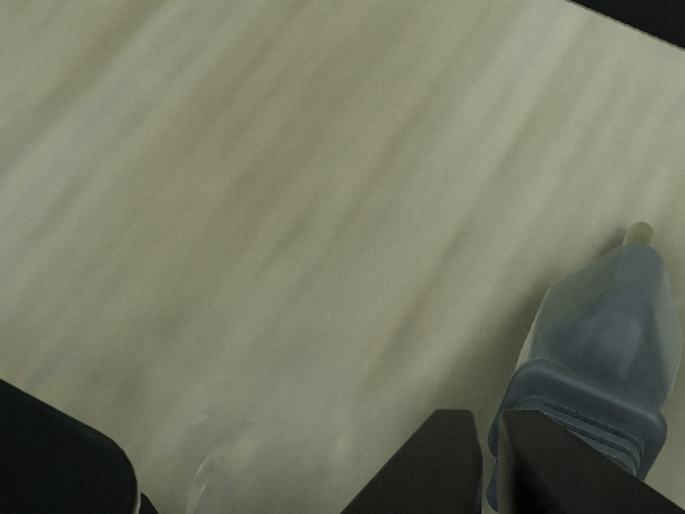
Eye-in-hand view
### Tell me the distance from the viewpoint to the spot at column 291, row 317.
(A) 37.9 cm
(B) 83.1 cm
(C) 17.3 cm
(C) 17.3 cm

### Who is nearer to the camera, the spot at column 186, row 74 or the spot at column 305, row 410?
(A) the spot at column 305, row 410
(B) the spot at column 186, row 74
(A) the spot at column 305, row 410

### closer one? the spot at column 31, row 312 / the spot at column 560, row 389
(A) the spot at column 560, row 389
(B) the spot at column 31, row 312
(A) the spot at column 560, row 389

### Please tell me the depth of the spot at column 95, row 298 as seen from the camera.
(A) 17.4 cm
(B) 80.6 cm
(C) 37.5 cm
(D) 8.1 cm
(A) 17.4 cm

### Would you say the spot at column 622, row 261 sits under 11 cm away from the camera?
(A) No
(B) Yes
(A) No

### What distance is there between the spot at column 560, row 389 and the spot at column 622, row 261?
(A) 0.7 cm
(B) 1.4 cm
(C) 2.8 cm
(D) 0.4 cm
(C) 2.8 cm

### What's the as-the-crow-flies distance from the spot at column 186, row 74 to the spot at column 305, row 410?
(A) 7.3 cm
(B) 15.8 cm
(A) 7.3 cm

